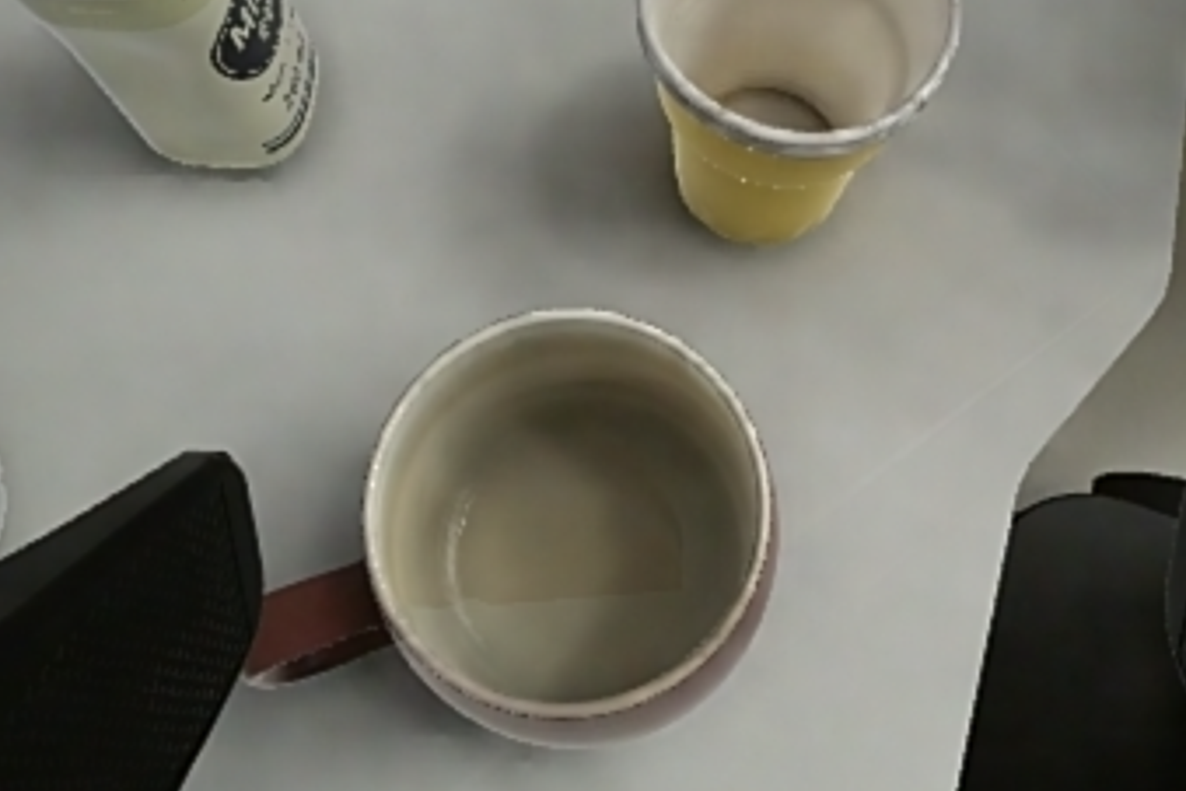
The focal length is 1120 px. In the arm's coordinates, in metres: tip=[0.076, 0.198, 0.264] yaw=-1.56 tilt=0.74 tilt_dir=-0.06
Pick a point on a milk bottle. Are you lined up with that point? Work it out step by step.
Milk bottle: at (169, 26)
Going straight down, the gripper lands at: (664, 621)
Error right in the picture ≈ -0.117 m
Error up in the picture ≈ 0.125 m
Picture right, in the arm's axes = (cos(yaw), sin(yaw)) = (cos(-1.56), sin(-1.56)) = (0.011, -1.000)
Picture up, in the arm's axes = (-sin(yaw), cos(yaw)) = (1.000, 0.011)
Move = error right × picture right + error up × picture up = -0.117 × (0.011, -1.000) + 0.125 × (1.000, 0.011) = (0.124, 0.118) m
Goal = tip + move = (0.076, 0.198) + (0.124, 0.118) = (0.200, 0.316) m
Distance to move = √(0.124² + 0.118²) = 0.171 m
Lined up (within 0.02 m)? 0.171 ≥ 0.02, so no
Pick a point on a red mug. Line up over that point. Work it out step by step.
Red mug: at (634, 519)
Going straight down, the gripper lands at: (664, 621)
Error right in the picture ≈ -0.008 m
Error up in the picture ≈ 0.026 m
Picture right, in the arm's axes = (cos(yaw), sin(yaw)) = (cos(-1.56), sin(-1.56)) = (0.011, -1.000)
Picture up, in the arm's axes = (-sin(yaw), cos(yaw)) = (1.000, 0.011)
Move = error right × picture right + error up × picture up = -0.008 × (0.011, -1.000) + 0.026 × (1.000, 0.011) = (0.026, 0.008) m
Goal = tip + move = (0.076, 0.198) + (0.026, 0.008) = (0.102, 0.206) m
Distance to move = √(0.026² + 0.008²) = 0.027 m
Lined up to begin with (within 0.02 m)? 0.027 ≥ 0.02, so no
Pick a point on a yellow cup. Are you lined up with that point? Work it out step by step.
Yellow cup: at (823, 29)
Going straight down, the gripper lands at: (664, 621)
Error right in the picture ≈ 0.040 m
Error up in the picture ≈ 0.153 m
Picture right, in the arm's axes = (cos(yaw), sin(yaw)) = (cos(-1.56), sin(-1.56)) = (0.011, -1.000)
Picture up, in the arm's axes = (-sin(yaw), cos(yaw)) = (1.000, 0.011)
Move = error right × picture right + error up × picture up = 0.040 × (0.011, -1.000) + 0.153 × (1.000, 0.011) = (0.153, -0.038) m
Goal = tip + move = (0.076, 0.198) + (0.153, -0.038) = (0.229, 0.160) m
Distance to move = √(0.153² + (-0.038)²) = 0.158 m
Lined up (within 0.02 m)? 0.158 ≥ 0.02, so no
